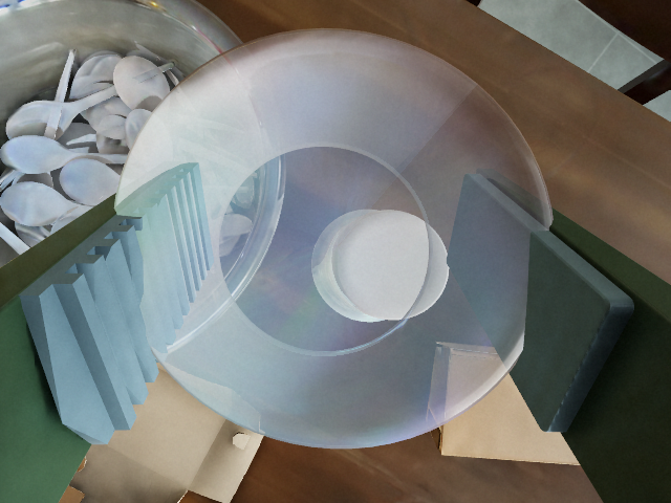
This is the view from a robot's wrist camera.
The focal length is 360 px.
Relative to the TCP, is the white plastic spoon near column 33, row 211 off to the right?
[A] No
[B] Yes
[A] No

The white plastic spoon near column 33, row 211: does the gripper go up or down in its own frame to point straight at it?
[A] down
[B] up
[A] down

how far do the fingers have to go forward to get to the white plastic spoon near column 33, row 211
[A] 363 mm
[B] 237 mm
[B] 237 mm

